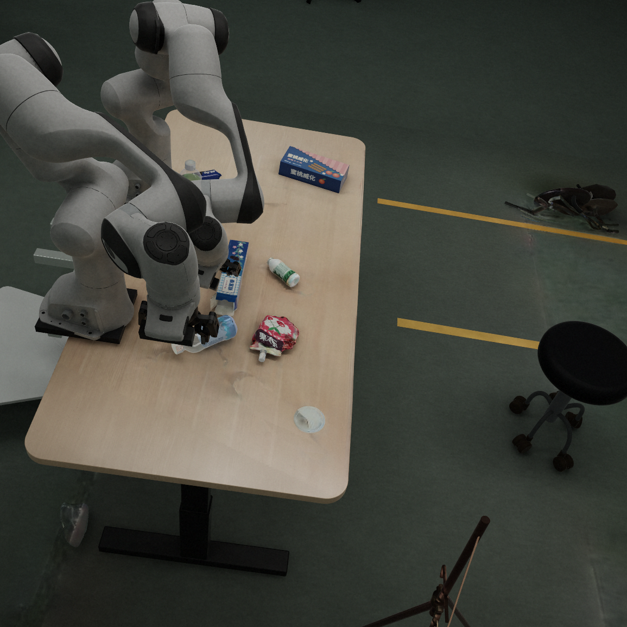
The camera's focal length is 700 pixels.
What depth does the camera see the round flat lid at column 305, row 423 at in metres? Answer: 1.62m
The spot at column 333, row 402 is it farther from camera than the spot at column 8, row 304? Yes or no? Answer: No
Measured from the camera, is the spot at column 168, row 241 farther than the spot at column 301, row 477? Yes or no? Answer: No
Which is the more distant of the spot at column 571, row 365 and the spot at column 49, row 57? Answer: The spot at column 571, row 365
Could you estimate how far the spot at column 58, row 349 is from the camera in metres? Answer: 2.32m
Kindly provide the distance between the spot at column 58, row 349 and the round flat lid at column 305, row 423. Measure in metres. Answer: 1.09m
